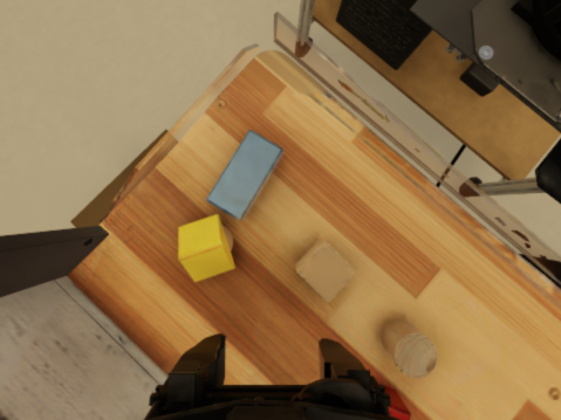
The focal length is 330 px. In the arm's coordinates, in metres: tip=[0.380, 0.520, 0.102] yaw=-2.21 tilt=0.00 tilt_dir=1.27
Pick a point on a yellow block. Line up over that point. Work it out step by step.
Yellow block: pixel (195, 246)
Where the gripper would land: (273, 314)
Error right in the picture ≈ -0.050 m
Error up in the picture ≈ 0.057 m
Picture right, in the arm's axes = (cos(yaw), sin(yaw)) = (cos(-2.21), sin(-2.21)) = (-0.597, -0.803)
Picture up, in the arm's axes = (-sin(yaw), cos(yaw)) = (0.803, -0.597)
Move = error right · picture right + error up · picture up = -0.050 · (-0.597, -0.803) + 0.057 · (0.803, -0.597) = (0.076, 0.006) m
Goal = tip + move = (0.380, 0.520) + (0.076, 0.006) = (0.456, 0.526) m
Length of the move = √(0.076² + 0.006²) = 0.076 m
Lined up to begin with (within 0.02 m)? 0.076 ≥ 0.02, so no
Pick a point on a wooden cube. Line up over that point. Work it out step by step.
Wooden cube: pixel (330, 263)
Where the gripper would land: (273, 314)
Error right in the picture ≈ 0.039 m
Error up in the picture ≈ 0.043 m
Picture right, in the arm's axes = (cos(yaw), sin(yaw)) = (cos(-2.21), sin(-2.21)) = (-0.597, -0.803)
Picture up, in the arm's axes = (-sin(yaw), cos(yaw)) = (0.803, -0.597)
Move = error right · picture right + error up · picture up = 0.039 · (-0.597, -0.803) + 0.043 · (0.803, -0.597) = (0.011, -0.057) m
Goal = tip + move = (0.380, 0.520) + (0.011, -0.057) = (0.391, 0.463) m
Length of the move = √(0.011² + (-0.057)²) = 0.058 m
Lined up to begin with (within 0.02 m)? 0.058 ≥ 0.02, so no
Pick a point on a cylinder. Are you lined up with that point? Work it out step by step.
Cylinder: pixel (419, 359)
Where the gripper would land: (273, 314)
Error right in the picture ≈ 0.097 m
Error up in the picture ≈ -0.019 m
Picture right, in the arm's axes = (cos(yaw), sin(yaw)) = (cos(-2.21), sin(-2.21)) = (-0.597, -0.803)
Picture up, in the arm's axes = (-sin(yaw), cos(yaw)) = (0.803, -0.597)
Move = error right · picture right + error up · picture up = 0.097 · (-0.597, -0.803) + (-0.019) · (0.803, -0.597) = (-0.073, -0.067) m
Goal = tip + move = (0.380, 0.520) + (-0.073, -0.067) = (0.307, 0.453) m
Length of the move = √((-0.073)² + (-0.067)²) = 0.099 m
Lined up (within 0.02 m)? 0.099 ≥ 0.02, so no
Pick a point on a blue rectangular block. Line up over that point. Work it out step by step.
Blue rectangular block: pixel (251, 164)
Where the gripper would land: (273, 314)
Error right in the picture ≈ -0.016 m
Error up in the picture ≈ 0.112 m
Picture right, in the arm's axes = (cos(yaw), sin(yaw)) = (cos(-2.21), sin(-2.21)) = (-0.597, -0.803)
Picture up, in the arm's axes = (-sin(yaw), cos(yaw)) = (0.803, -0.597)
Move = error right · picture right + error up · picture up = -0.016 · (-0.597, -0.803) + 0.112 · (0.803, -0.597) = (0.099, -0.054) m
Goal = tip + move = (0.380, 0.520) + (0.099, -0.054) = (0.479, 0.466) m
Length of the move = √(0.099² + (-0.054)²) = 0.113 m
Lined up to begin with (within 0.02 m)? 0.113 ≥ 0.02, so no
